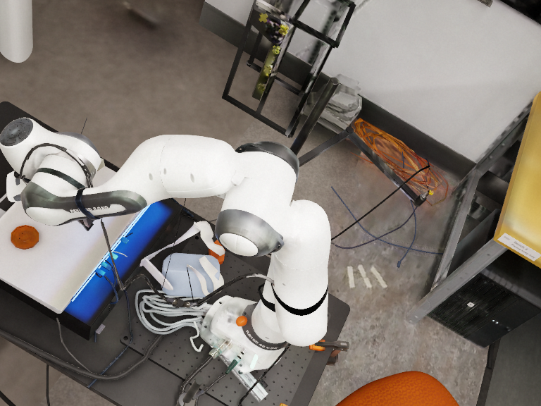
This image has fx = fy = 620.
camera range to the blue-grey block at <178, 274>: 1.60 meters
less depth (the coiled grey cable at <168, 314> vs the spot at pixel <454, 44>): the coiled grey cable at <168, 314>
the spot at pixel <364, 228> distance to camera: 2.93 meters
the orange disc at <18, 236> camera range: 1.48 meters
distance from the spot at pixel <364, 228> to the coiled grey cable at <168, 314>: 1.52 meters
